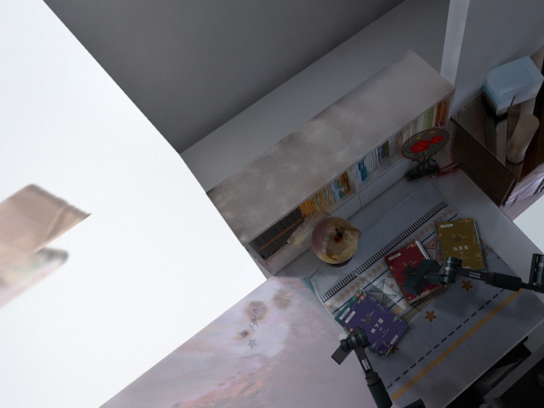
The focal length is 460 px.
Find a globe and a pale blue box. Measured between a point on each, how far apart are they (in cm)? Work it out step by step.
Globe: pixel (332, 244), depth ≈ 182.3 cm
Pale blue box: pixel (507, 84), depth ≈ 188.6 cm
Difference in the image plane ≈ 96.5 cm
Depth difference = 188.6 − 182.3 = 6.3 cm
Distance = √(difference in the image plane² + depth difference²) = √(96.5² + 6.3²) = 96.7 cm
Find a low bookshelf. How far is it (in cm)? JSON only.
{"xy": [298, 249], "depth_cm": 203.7}
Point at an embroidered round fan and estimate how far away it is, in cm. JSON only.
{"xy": [426, 139], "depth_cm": 191.1}
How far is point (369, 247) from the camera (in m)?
2.07
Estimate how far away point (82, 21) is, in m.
2.17
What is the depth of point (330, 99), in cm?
329.4
